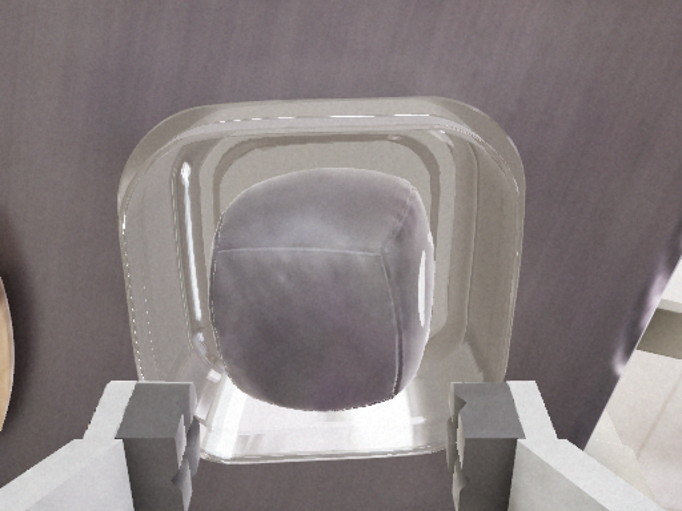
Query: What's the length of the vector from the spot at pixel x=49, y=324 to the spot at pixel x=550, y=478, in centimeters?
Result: My estimate is 14.3 cm.
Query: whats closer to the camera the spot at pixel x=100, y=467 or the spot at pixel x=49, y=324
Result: The closer one is the spot at pixel x=100, y=467.
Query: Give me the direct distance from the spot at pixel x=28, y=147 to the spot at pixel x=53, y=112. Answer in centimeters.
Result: It's about 1.1 cm.
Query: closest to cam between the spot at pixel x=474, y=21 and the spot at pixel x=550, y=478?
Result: The spot at pixel x=550, y=478, I think.
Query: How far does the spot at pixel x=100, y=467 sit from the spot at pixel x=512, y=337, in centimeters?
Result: 12.3 cm or so.
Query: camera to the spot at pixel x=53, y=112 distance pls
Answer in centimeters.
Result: It's 18.0 cm away.
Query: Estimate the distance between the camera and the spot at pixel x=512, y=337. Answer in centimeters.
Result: That's 20.9 cm.
